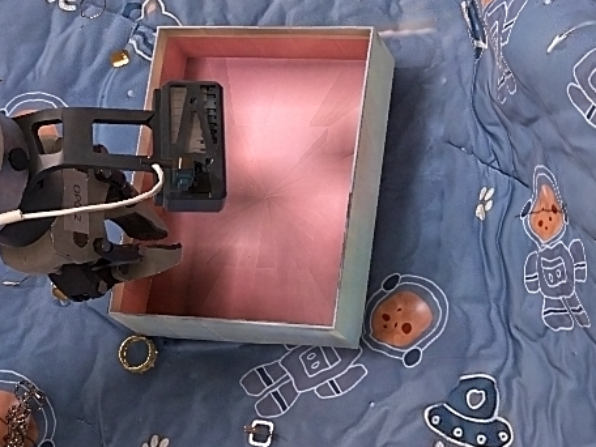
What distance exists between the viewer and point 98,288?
0.866 meters

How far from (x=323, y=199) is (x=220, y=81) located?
0.119 meters

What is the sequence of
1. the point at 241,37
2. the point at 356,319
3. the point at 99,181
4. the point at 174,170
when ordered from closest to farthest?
the point at 174,170 < the point at 99,181 < the point at 356,319 < the point at 241,37

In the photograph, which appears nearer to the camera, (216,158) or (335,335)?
(216,158)

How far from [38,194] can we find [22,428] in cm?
24.6

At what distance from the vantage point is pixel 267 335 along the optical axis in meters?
0.952

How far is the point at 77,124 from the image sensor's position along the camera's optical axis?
79.9 cm

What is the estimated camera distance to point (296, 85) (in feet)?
3.354

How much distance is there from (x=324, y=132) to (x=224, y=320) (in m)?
0.155

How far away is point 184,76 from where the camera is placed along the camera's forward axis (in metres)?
1.050

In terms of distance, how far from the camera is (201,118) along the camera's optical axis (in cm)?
80.6

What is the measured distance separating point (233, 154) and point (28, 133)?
9.38 inches

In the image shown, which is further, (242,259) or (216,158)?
(242,259)

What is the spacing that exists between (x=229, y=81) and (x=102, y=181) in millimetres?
191

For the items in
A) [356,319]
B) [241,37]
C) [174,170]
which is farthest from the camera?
[241,37]

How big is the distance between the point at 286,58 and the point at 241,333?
198 mm

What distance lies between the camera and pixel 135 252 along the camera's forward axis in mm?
878

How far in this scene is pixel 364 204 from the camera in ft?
3.135

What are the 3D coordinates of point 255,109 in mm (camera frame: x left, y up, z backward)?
(29, 78, -1026)

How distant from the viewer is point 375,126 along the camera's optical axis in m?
0.974

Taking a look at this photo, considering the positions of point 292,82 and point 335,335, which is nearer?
point 335,335

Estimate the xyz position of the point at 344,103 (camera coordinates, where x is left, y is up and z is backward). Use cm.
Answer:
(-3.1, 8.0, -100.7)

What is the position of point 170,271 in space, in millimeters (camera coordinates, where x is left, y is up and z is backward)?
(85, -32, -1009)
